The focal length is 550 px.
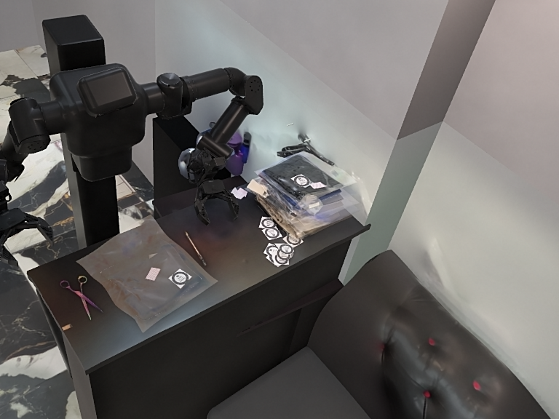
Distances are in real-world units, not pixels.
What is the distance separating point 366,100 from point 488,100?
1.220 ft

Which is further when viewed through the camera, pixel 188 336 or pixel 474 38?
pixel 188 336

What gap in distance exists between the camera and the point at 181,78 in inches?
73.37

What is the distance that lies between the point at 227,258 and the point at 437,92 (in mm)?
850

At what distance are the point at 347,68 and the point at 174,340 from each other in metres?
1.040

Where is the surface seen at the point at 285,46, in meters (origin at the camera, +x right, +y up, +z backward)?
(0.023, 0.596, -2.023)

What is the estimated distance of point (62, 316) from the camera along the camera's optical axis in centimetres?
158.1

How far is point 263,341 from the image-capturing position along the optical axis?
2222 mm

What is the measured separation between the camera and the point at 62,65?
1753mm

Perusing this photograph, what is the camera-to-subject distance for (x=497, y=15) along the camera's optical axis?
1.582 metres

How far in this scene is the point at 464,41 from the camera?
1.614m

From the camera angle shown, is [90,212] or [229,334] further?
[90,212]

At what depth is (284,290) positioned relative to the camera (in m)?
2.028

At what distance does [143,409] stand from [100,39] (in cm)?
126.5

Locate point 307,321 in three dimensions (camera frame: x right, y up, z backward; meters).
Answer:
(0.116, -0.467, -2.293)

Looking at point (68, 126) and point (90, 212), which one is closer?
point (68, 126)

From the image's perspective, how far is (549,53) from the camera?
1.503 m
